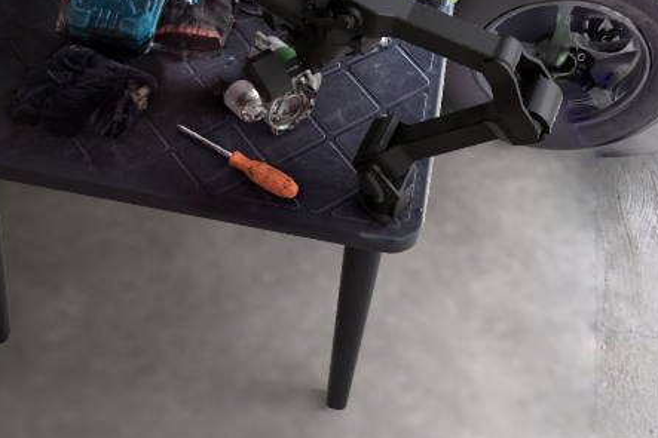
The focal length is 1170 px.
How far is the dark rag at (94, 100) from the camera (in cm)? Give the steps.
Physical span ≈ 17.5 cm
Edge pixels: (26, 73), (136, 118)
Span in the image = √((136 − 26)² + (118 − 73)²) = 119 px
Depth = focal length × physical span / span in the image = 1170 × 17.5 / 119 = 172.1 cm
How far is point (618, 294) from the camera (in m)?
2.449
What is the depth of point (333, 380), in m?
2.070
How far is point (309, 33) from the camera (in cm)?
145.1
